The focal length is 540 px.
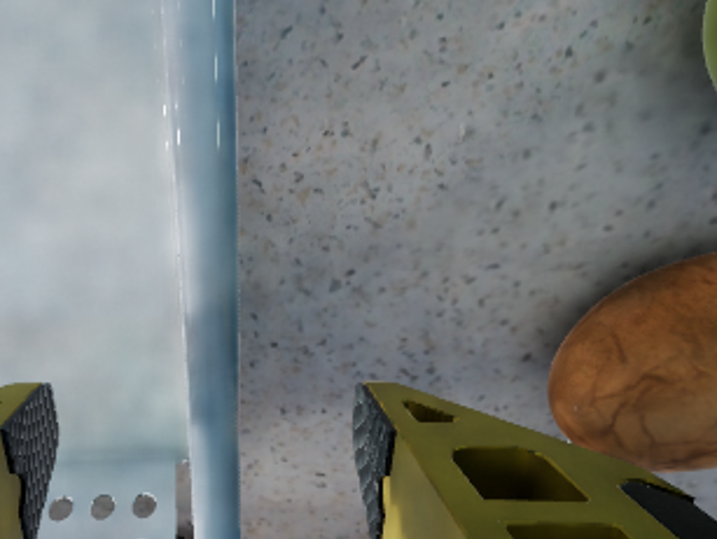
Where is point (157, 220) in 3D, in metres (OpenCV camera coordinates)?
(-0.064, -0.017, 0.155)

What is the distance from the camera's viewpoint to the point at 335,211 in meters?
0.173

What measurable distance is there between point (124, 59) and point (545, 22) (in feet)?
0.381

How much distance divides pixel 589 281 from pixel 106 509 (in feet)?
0.685

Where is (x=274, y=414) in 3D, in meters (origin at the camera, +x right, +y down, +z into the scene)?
(-0.039, 0.050, 0.220)

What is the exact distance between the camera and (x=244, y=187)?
16.0cm

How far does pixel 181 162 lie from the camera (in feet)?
0.206

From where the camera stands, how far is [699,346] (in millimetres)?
191

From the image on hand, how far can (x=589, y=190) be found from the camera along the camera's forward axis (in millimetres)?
193

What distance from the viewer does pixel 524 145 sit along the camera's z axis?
6.95 inches

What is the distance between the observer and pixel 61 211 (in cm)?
14.4

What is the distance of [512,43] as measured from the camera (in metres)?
0.156
